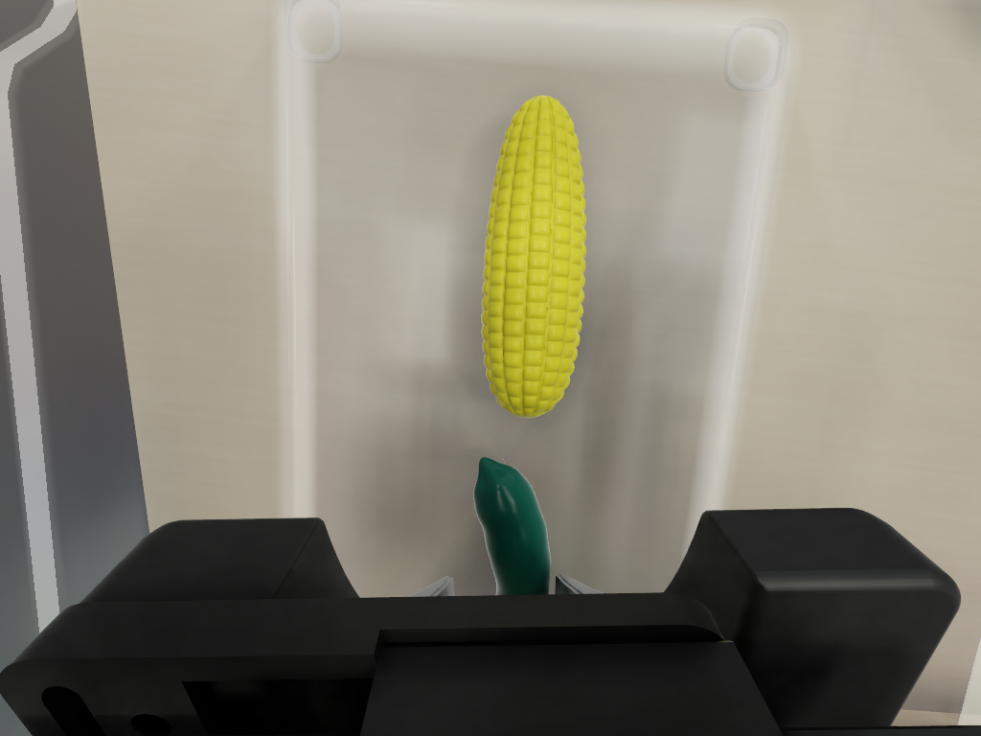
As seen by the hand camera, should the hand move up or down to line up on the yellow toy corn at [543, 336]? up
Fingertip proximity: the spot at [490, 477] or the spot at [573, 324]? spot at [490, 477]
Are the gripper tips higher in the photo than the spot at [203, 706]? yes
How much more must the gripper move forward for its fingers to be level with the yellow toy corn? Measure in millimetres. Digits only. 5
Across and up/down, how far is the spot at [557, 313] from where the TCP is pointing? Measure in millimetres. right 13; up 95
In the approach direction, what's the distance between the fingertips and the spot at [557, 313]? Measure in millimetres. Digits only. 7
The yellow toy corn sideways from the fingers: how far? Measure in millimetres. right 10
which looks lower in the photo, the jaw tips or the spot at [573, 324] the jaw tips
